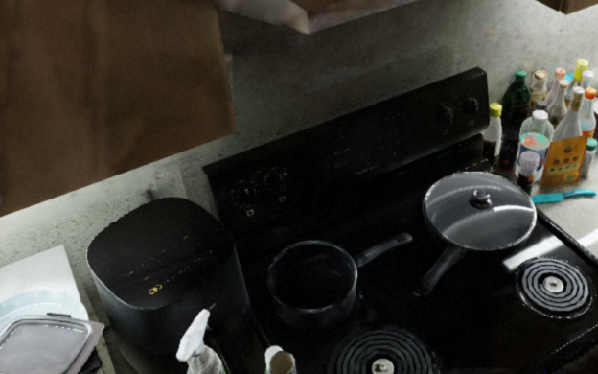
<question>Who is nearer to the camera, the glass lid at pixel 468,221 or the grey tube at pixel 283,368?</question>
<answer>grey tube</answer>
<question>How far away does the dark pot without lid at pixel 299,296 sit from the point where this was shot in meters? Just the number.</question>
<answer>1.40</answer>
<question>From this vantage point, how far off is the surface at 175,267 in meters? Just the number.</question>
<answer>1.20</answer>
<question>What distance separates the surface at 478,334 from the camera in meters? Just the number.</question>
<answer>1.30</answer>
